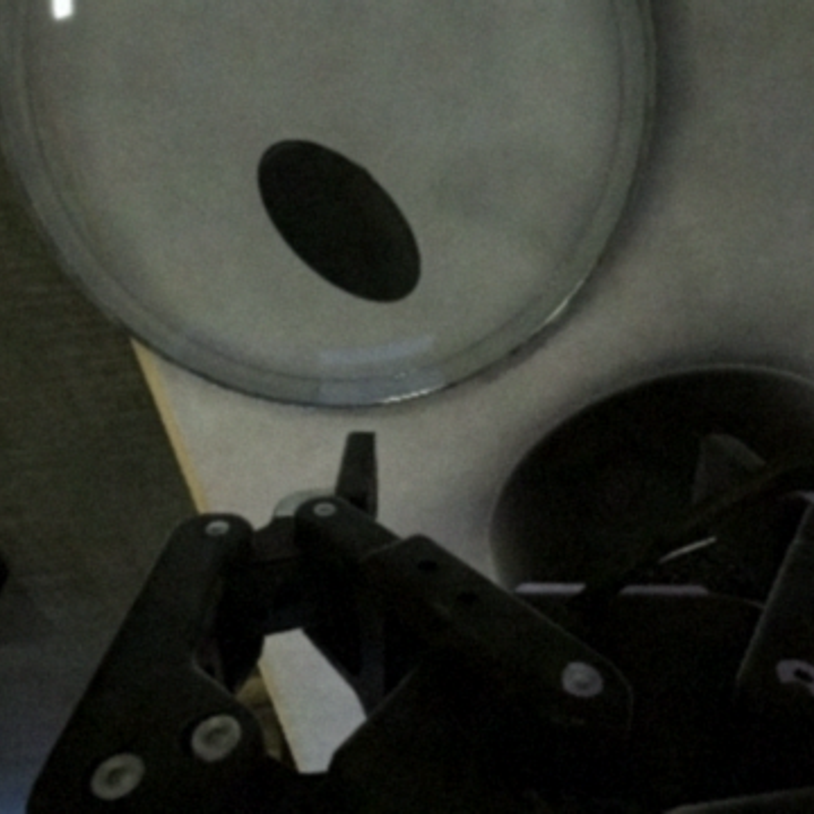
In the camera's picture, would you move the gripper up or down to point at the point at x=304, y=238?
up
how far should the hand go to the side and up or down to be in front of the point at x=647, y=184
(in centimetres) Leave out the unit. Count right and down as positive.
+6.7, -6.6
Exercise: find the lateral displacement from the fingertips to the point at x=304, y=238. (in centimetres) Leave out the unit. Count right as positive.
-6.6
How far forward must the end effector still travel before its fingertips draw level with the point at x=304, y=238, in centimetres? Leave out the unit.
4.4
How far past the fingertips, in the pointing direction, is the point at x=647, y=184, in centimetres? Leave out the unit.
12.3
